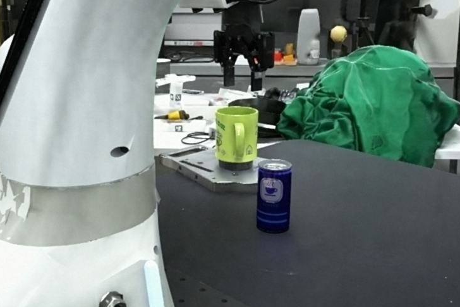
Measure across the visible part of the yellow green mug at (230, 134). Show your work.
True size ~ 8.2 cm
Edge pixels: (215, 134), (257, 134)
Apparent size = 257 - 215 = 42 px
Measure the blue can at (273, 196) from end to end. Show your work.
True size ~ 11.6 cm
Edge pixels: (272, 233), (275, 159)
Apparent size = sqrt((275 - 272)**2 + (233 - 159)**2) = 74 px
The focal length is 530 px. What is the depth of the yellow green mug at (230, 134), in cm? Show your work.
Distance from the camera = focal length * true size / apparent size = 530 * 8.2 / 42 = 103.5 cm
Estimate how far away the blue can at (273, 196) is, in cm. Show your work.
Distance from the camera = focal length * true size / apparent size = 530 * 11.6 / 74 = 83.1 cm
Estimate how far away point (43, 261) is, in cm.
33.2
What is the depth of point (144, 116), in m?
0.36
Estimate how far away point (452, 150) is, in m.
1.35
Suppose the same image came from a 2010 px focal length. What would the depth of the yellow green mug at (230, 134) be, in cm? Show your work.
Distance from the camera = focal length * true size / apparent size = 2010 * 8.2 / 42 = 392.4 cm
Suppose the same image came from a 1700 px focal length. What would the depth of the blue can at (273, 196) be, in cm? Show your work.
Distance from the camera = focal length * true size / apparent size = 1700 * 11.6 / 74 = 266.5 cm
